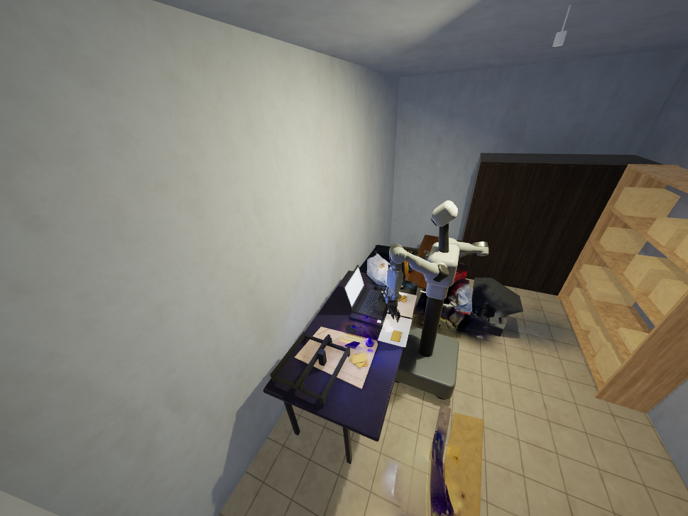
- how far the translucent white plastic bag seen at (x=378, y=276) from the white sheet seen at (x=402, y=328)
A. 0.35 m B. 0.64 m
- B
- Which is closer to where the photo was taken from, the white sheet seen at (x=402, y=328) or the translucent white plastic bag seen at (x=378, y=276)?
A. the white sheet B. the translucent white plastic bag
- A
- If you measured straight from the surface at (x=346, y=374) to the black laptop seen at (x=371, y=299) with a ruler, what would you get?
A. 0.74 m B. 1.50 m C. 3.02 m
- A
- Please tell me the depth of the black laptop seen at (x=371, y=299) as seen from the camera.
A. 1.18 m B. 2.18 m C. 4.03 m D. 0.64 m
- B
- Compare the surface at (x=346, y=374) with the surface at (x=422, y=375): which one is closer to the camera?
A. the surface at (x=346, y=374) B. the surface at (x=422, y=375)
- A
- In this image, is the surface at (x=368, y=308) over 4.7 m away from the camera?
A. No B. Yes
- A
